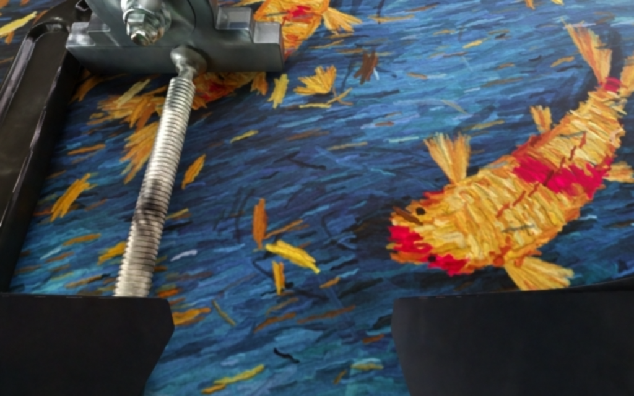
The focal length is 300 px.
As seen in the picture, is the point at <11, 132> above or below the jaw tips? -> Above
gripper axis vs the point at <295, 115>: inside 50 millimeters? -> Yes
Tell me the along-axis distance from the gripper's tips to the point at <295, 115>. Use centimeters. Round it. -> 16 centimeters
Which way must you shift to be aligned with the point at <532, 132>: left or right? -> Right
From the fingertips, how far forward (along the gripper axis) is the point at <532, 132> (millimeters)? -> 147 millimeters
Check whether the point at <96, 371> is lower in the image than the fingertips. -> Yes
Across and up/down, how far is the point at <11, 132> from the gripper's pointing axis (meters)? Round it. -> 0.19 meters left, then 0.03 meters up
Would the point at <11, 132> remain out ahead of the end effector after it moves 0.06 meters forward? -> Yes
